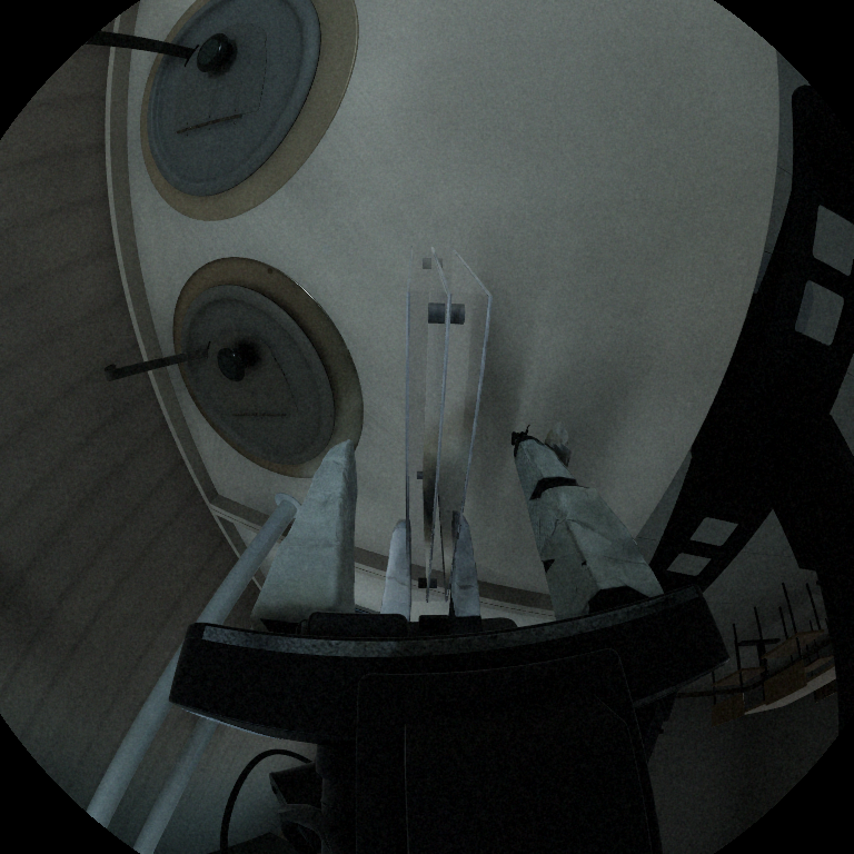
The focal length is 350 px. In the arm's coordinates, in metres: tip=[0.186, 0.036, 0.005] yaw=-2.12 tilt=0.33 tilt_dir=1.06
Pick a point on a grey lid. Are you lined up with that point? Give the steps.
Grey lid: at (204, 106)
Going straight down, the gripper lands at: (459, 400)
Gap right in the image: about -0.295 m
Gap up in the image: about 0.209 m
Image right, in the arm's axes = (cos(yaw), sin(yaw)) = (cos(-2.12), sin(-2.12)) = (-0.522, -0.853)
Image up, in the arm's axes = (-sin(yaw), cos(yaw)) = (0.853, -0.522)
Move = gap right * image right + gap up * image up = -0.295 * (-0.522, -0.853) + 0.209 * (0.853, -0.522) = (0.332, 0.143) m
New position = tip + move = (0.186, 0.036) + (0.332, 0.143) = (0.518, 0.179) m
Distance to move = sqrt(0.332^2 + 0.143^2) = 0.361 m
Lined up (within 0.02 m)? 0.361 >= 0.02, so no
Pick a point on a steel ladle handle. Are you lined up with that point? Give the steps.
Steel ladle handle: at (132, 369)
Going straight down, the gripper lands at: (459, 400)
Gap right in the image: about -0.391 m
Gap up in the image: about -0.067 m, ignoring height (the point only appears above the landing spot because of the viewpoint)
Image right, in the arm's axes = (cos(yaw), sin(yaw)) = (cos(-2.12), sin(-2.12)) = (-0.522, -0.853)
Image up, in the arm's axes = (-sin(yaw), cos(yaw)) = (0.853, -0.522)
Move = gap right * image right + gap up * image up = -0.391 * (-0.522, -0.853) + (-0.067) * (0.853, -0.522) = (0.147, 0.368) m
New position = tip + move = (0.186, 0.036) + (0.147, 0.368) = (0.333, 0.404) m
Distance to move = sqrt(0.147^2 + 0.368^2) = 0.396 m
Lined up (within 0.02 m)? 0.396 >= 0.02, so no
